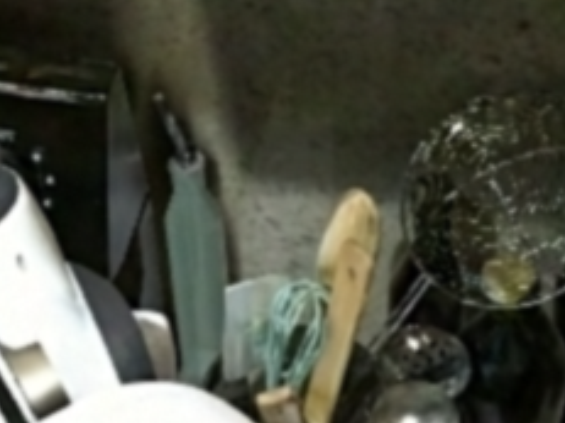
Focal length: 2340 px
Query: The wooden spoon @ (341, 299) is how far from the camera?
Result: ~1.47 m.
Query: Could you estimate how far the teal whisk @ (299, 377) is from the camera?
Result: ~1.52 m.
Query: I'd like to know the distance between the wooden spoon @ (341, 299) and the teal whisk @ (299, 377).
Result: ~0.08 m.
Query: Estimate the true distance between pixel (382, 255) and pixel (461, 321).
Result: ~0.09 m.
